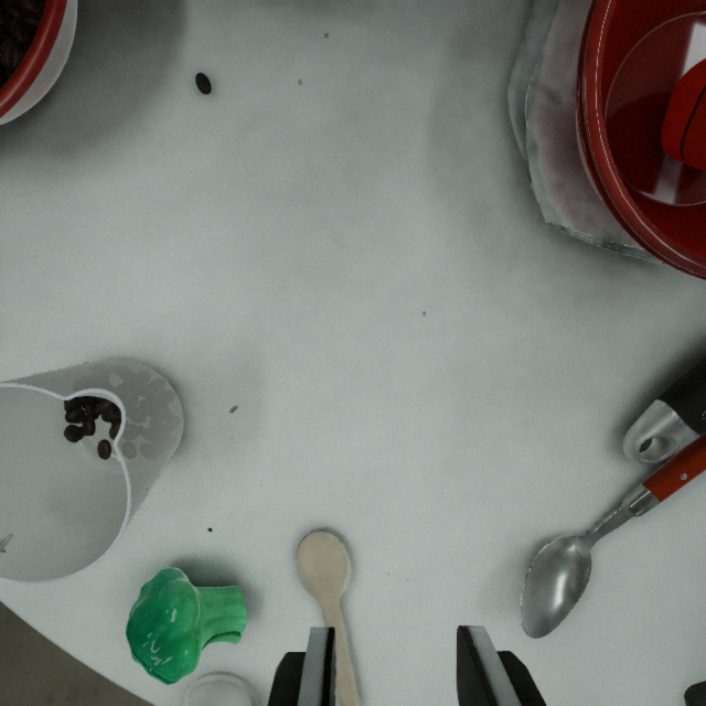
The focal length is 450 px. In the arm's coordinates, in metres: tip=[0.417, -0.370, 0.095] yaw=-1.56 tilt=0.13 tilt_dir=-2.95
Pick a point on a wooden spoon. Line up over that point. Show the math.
Wooden spoon: at (323, 555)
Spot straight below the gripper: (366, 443)
Gap right in the image ≈ -0.026 m
Gap up in the image ≈ -0.070 m
Image right, in the arm's axes = (cos(yaw), sin(yaw)) = (cos(-1.56), sin(-1.56)) = (0.011, -1.000)
Image up, in the arm's axes = (-sin(yaw), cos(yaw)) = (1.000, 0.011)
Move = gap right · image right + gap up · image up = -0.026 · (0.011, -1.000) + (-0.070) · (1.000, 0.011) = (-0.070, 0.025) m
Goal = tip + move = (0.417, -0.370) + (-0.070, 0.025) = (0.347, -0.345) m
Distance to move = √((-0.070)² + 0.025²) = 0.074 m
Already lined up (within 0.02 m)? 0.074 ≥ 0.02, so no
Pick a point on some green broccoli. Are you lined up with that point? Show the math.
Green broccoli: at (169, 612)
Spot straight below the gripper: (366, 443)
Gap right in the image ≈ -0.104 m
Gap up in the image ≈ -0.075 m
Image right, in the arm's axes = (cos(yaw), sin(yaw)) = (cos(-1.56), sin(-1.56)) = (0.011, -1.000)
Image up, in the arm's axes = (-sin(yaw), cos(yaw)) = (1.000, 0.011)
Move = gap right · image right + gap up · image up = -0.104 · (0.011, -1.000) + (-0.075) · (1.000, 0.011) = (-0.076, 0.103) m
Goal = tip + move = (0.417, -0.370) + (-0.076, 0.103) = (0.341, -0.267) m
Distance to move = √((-0.076)² + 0.103²) = 0.128 m
Lined up (within 0.02 m)? 0.128 ≥ 0.02, so no
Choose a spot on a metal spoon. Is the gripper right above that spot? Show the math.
Metal spoon: at (556, 577)
Spot straight below the gripper: (366, 443)
Gap right in the image ≈ 0.117 m
Gap up in the image ≈ -0.085 m
Image right, in the arm's axes = (cos(yaw), sin(yaw)) = (cos(-1.56), sin(-1.56)) = (0.011, -1.000)
Image up, in the arm's axes = (-sin(yaw), cos(yaw)) = (1.000, 0.011)
Move = gap right · image right + gap up · image up = 0.117 · (0.011, -1.000) + (-0.085) · (1.000, 0.011) = (-0.084, -0.118) m
Goal = tip + move = (0.417, -0.370) + (-0.084, -0.118) = (0.333, -0.488) m
Distance to move = √((-0.084)² + (-0.118)²) = 0.145 m
Lined up (within 0.02 m)? 0.145 ≥ 0.02, so no
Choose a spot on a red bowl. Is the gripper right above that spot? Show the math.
Red bowl: at (45, 73)
Spot straight below the gripper: (366, 443)
Gap right in the image ≈ -0.137 m
Gap up in the image ≈ 0.179 m
Image right, in the arm's axes = (cos(yaw), sin(yaw)) = (cos(-1.56), sin(-1.56)) = (0.011, -1.000)
Image up, in the arm's axes = (-sin(yaw), cos(yaw)) = (1.000, 0.011)
Move = gap right · image right + gap up · image up = -0.137 · (0.011, -1.000) + 0.179 · (1.000, 0.011) = (0.177, 0.139) m
Goal = tip + move = (0.417, -0.370) + (0.177, 0.139) = (0.594, -0.231) m
Distance to move = √(0.177² + 0.139²) = 0.225 m
Lined up (within 0.02 m)? 0.225 ≥ 0.02, so no
